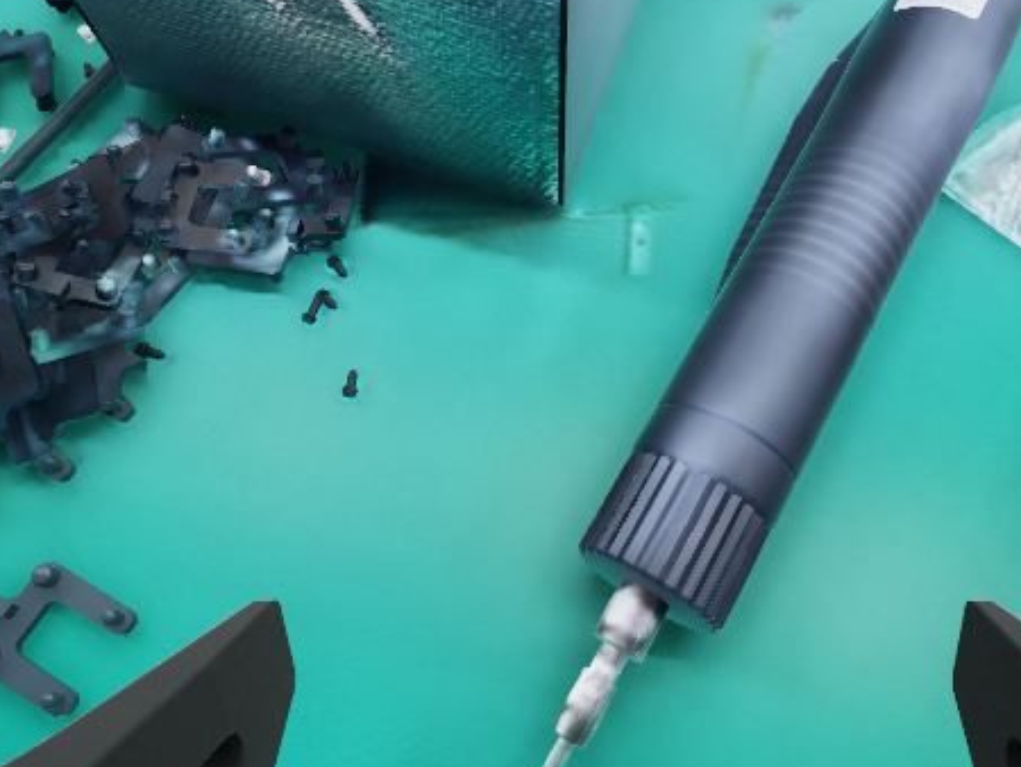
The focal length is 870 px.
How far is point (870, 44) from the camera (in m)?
0.224
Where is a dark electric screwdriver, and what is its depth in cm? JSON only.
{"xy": [901, 132], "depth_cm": 20.1}
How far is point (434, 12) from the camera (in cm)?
17.4
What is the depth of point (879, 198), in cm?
19.4
